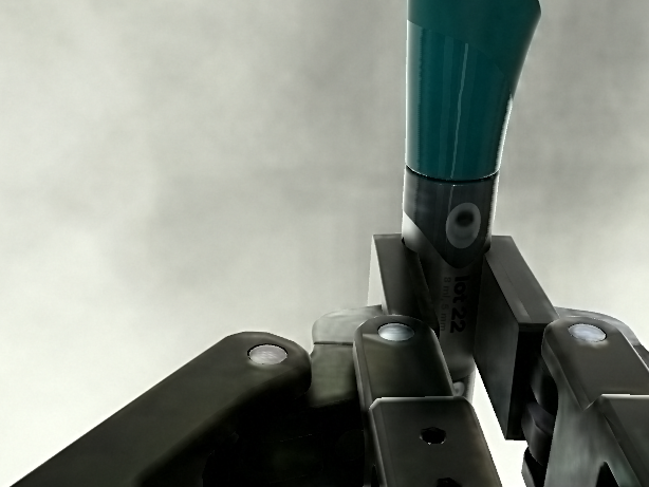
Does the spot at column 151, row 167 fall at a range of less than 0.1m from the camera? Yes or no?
No.
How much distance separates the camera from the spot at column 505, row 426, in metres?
0.142m, roughly.
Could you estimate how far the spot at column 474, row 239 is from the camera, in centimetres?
Estimated at 15.4cm.
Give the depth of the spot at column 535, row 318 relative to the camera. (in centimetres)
Roughly 13.6cm from the viewpoint.
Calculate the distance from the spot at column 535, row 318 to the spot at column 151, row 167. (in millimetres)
Close to 103mm.
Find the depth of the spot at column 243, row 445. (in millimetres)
123mm.
